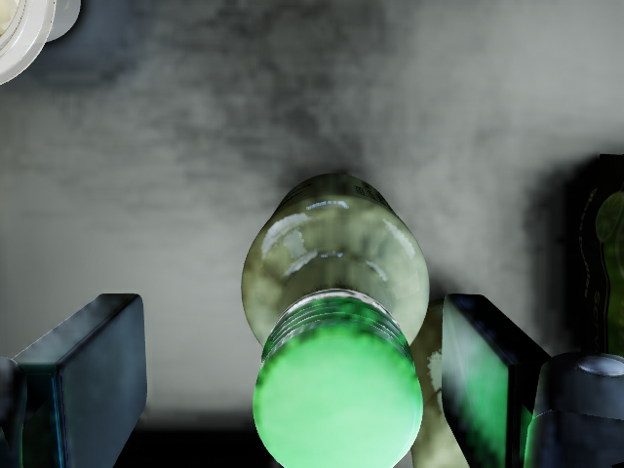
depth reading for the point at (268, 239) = 15.2 cm
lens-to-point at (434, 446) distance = 16.3 cm
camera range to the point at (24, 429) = 6.9 cm
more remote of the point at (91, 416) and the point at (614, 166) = the point at (614, 166)
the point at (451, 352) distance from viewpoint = 10.4 cm
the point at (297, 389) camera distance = 9.1 cm
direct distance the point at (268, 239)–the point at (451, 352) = 6.1 cm
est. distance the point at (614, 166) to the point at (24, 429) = 21.9 cm
